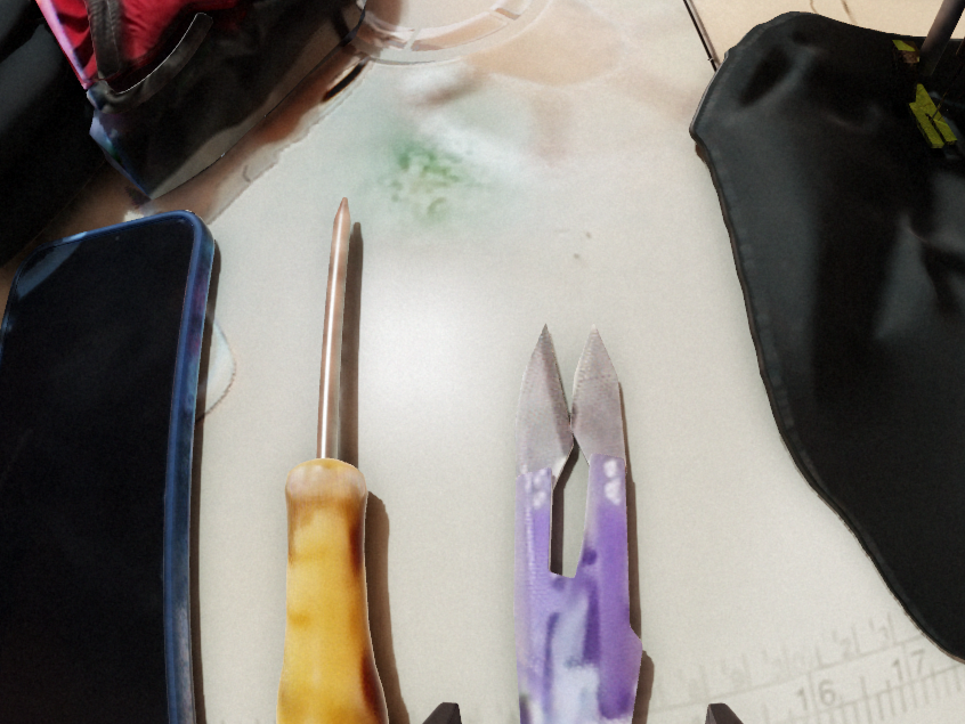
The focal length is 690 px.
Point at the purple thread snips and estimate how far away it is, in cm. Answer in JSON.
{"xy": [589, 658], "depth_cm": 13.8}
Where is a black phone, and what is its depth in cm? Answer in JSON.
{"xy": [110, 691], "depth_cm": 12.9}
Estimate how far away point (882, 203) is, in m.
0.19
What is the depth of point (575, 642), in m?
0.14
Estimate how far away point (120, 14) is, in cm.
15.2
